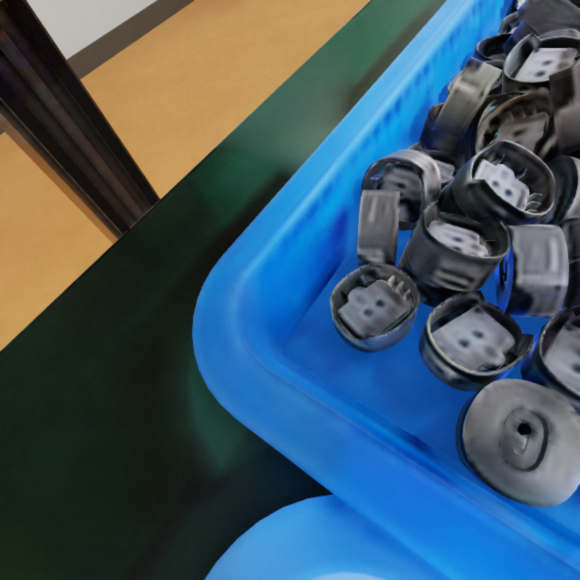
<question>How far back from the lens is the spot at pixel (430, 509) (cm)? Round it.</question>
<answer>It's about 7 cm away.</answer>
<question>Find the depth of the round housing at (441, 237). Report lengths in cm. Round it.</question>
<answer>Roughly 11 cm.</answer>
<question>What's the z-distance of the spot at pixel (105, 135) from the camera (cm)? Round it.</question>
<answer>About 48 cm from the camera.</answer>
